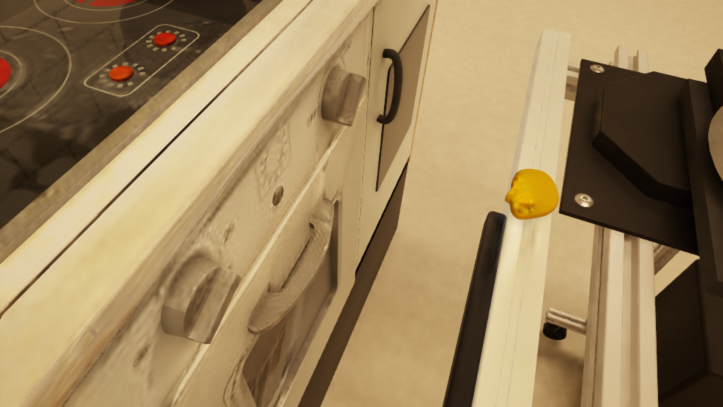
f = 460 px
Work out how far the cabinet door near 389,140 is from the camera's viewpoint.
=> 60.9 cm
Does the spot at 58,244 lie farther from the camera than the stove knob near 351,87?
=> no
The spot at 618,322 — depth?
=> 18.8 cm
Is the separation between the spot at 212,39 and the camera under 20 cm?
=> no
distance from the cabinet door near 389,140 to the stove knob near 351,87?
=> 27.1 cm
Please compare the spot at 332,390 and the spot at 169,114 and say which is nearer to the camera.
=> the spot at 169,114
Which one is deeper in the image, the spot at 432,344 or the spot at 134,3?
=> the spot at 432,344
Estimate the distance that separates the spot at 169,114 and the spot at 618,322.
=> 22.5 cm
